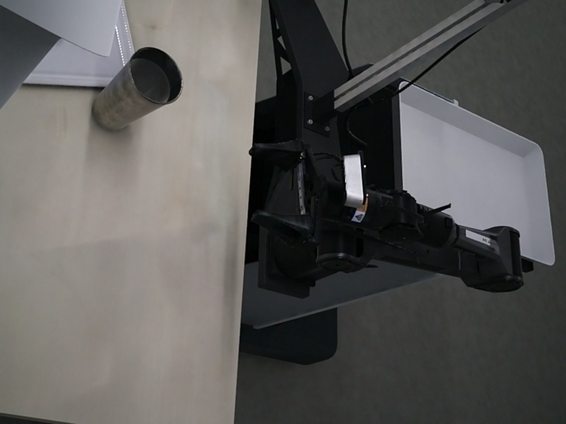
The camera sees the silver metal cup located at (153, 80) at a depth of one hundred twenty-eight centimetres.
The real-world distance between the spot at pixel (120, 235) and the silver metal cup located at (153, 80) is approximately twenty-four centimetres.
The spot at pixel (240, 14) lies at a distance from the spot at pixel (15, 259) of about sixty-six centimetres.
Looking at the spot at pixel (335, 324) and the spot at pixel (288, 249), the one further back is the spot at pixel (335, 324).
